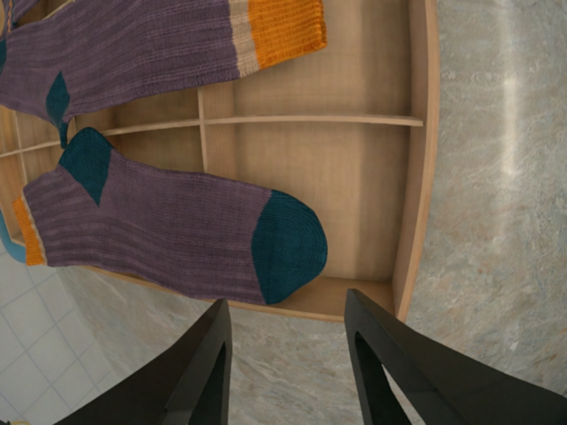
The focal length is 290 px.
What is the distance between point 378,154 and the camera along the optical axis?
0.519 feet

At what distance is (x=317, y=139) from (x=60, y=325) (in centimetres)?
46.8

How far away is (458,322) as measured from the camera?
0.618 feet

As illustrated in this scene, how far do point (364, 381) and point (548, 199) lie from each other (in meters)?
0.180

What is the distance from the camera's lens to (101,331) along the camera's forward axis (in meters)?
0.337

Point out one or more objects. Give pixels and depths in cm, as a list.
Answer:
- purple sock (253, 257): 16.1 cm

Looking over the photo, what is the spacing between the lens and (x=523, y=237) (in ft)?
0.499

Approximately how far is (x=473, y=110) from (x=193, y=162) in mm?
185

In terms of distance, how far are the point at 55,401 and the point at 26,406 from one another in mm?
58

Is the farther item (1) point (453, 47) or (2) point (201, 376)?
(1) point (453, 47)

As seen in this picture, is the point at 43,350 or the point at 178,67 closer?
the point at 178,67

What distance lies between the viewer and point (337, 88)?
0.494 feet

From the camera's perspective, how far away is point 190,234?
0.495ft

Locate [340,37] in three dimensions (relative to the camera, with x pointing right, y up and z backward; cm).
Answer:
(3.2, 9.9, -13.9)

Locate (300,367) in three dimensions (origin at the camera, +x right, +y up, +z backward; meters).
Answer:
(0.017, -0.149, -0.247)

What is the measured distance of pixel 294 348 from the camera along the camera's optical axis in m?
0.238

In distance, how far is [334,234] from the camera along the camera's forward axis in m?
0.183

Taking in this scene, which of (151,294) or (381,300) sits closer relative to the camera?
(381,300)
